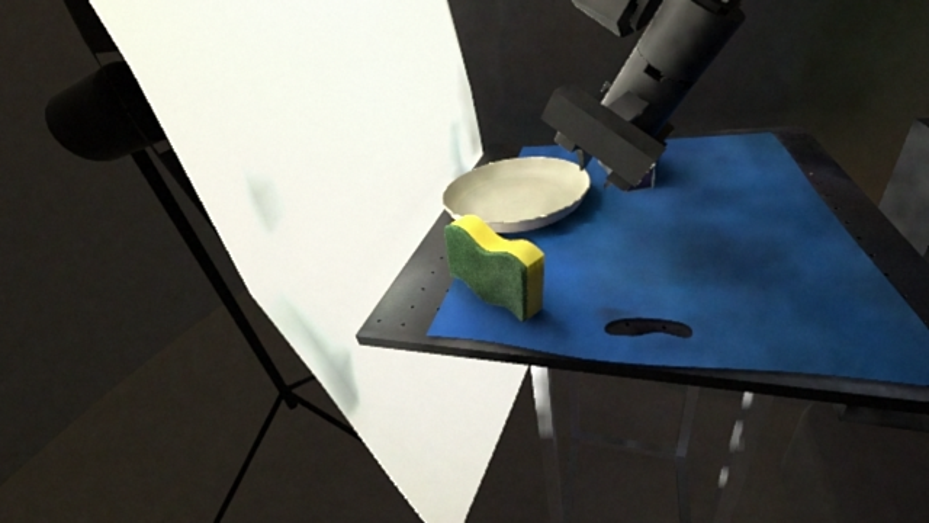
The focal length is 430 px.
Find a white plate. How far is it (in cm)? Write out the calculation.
Location: (558, 191)
Edges: (444, 205), (589, 184)
Span in pixels = sqrt((589 - 444)^2 + (205 - 184)^2) = 147 px
Actual span ≈ 19.7 cm
Distance = focal length * actual span / span in pixels = 430 * 19.7 / 147 = 57.6 cm
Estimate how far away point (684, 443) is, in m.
0.932
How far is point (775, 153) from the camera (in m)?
0.585
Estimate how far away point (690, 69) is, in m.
0.324
